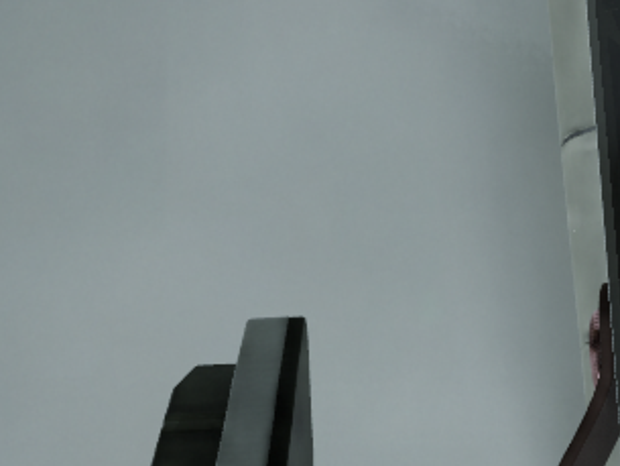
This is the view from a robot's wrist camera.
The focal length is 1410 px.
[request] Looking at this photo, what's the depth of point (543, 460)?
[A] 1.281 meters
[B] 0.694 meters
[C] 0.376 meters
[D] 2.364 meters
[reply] [B] 0.694 meters
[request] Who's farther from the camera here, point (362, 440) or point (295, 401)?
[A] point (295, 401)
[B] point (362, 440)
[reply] [B] point (362, 440)
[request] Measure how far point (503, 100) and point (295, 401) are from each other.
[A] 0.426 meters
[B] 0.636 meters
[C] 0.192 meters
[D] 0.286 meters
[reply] [B] 0.636 meters
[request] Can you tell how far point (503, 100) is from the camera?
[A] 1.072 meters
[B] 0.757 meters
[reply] [B] 0.757 meters
